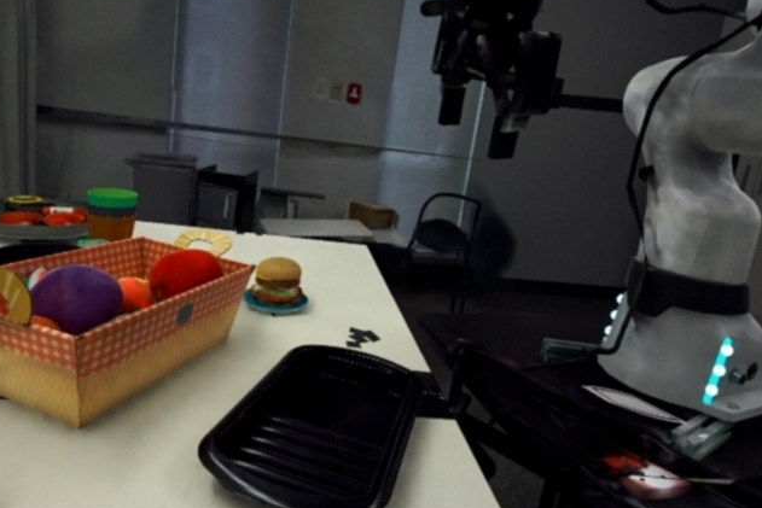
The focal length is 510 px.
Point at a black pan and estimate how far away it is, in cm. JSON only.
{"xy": [339, 419], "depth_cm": 50.5}
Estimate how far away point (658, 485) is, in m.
0.481
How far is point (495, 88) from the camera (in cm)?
41.0
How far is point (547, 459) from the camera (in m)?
0.529
